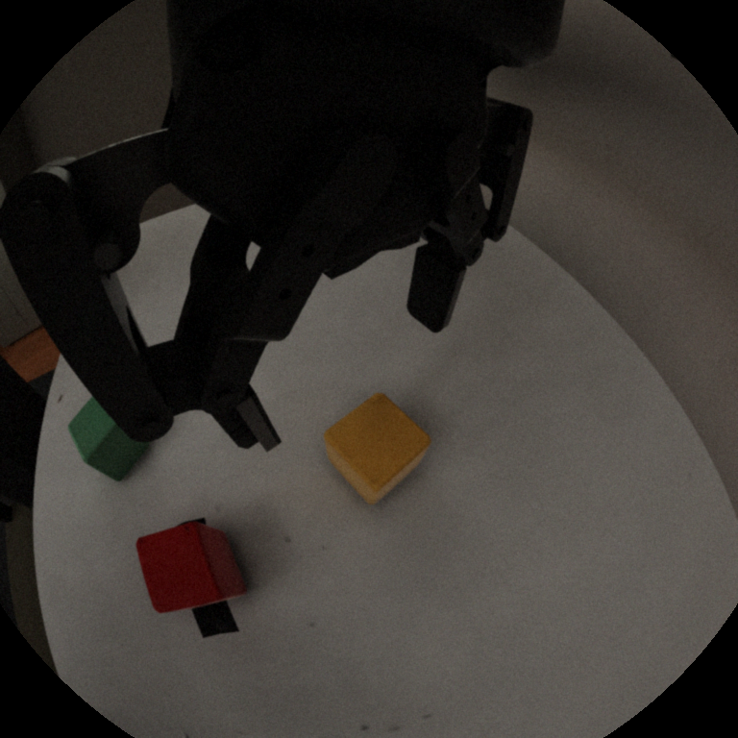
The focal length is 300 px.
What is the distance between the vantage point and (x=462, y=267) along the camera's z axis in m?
0.112

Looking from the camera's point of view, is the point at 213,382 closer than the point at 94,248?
No

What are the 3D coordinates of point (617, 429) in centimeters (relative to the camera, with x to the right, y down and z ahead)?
(25.6, 6.2, 23.3)

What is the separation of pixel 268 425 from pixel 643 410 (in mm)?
386

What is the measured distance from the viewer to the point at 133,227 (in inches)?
1.33

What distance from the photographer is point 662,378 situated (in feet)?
0.915

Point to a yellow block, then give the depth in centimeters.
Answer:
(370,435), 17.4 centimeters

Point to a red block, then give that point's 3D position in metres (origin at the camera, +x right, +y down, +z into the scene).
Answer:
[192, 566], at (-0.095, 0.106, 0.118)

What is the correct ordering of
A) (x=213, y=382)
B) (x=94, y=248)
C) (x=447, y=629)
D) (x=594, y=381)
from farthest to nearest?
(x=594, y=381)
(x=447, y=629)
(x=213, y=382)
(x=94, y=248)

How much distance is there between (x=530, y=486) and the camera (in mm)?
202

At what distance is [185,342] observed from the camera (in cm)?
6.6

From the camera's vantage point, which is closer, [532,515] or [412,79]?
[412,79]

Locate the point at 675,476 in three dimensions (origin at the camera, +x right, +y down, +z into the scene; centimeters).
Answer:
(34.1, 11.9, 19.5)

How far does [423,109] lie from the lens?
0.152 ft

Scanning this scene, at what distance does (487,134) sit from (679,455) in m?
0.400

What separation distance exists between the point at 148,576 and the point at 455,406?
9.98 inches

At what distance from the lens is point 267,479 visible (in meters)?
0.199

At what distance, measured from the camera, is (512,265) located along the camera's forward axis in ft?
1.272

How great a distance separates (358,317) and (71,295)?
279 mm
